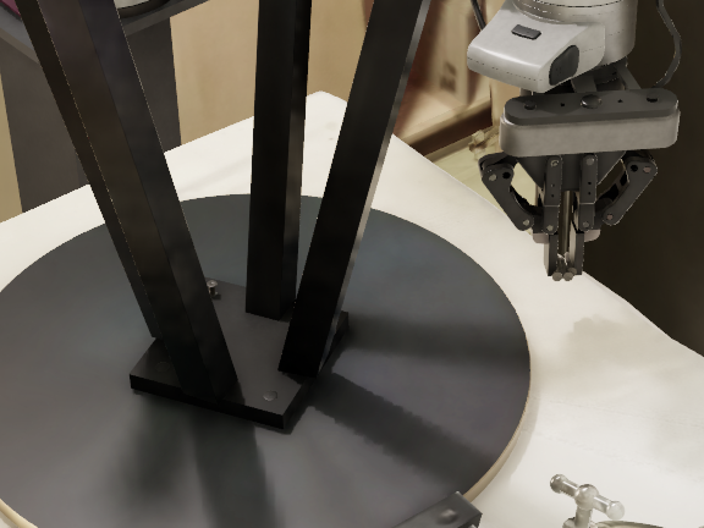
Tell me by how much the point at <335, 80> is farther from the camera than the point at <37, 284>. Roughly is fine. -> About 126 centimeters.
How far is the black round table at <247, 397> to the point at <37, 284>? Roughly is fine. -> About 23 centimeters.
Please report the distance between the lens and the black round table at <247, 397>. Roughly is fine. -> About 134 centimeters.
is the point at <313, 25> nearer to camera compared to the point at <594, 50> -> No.
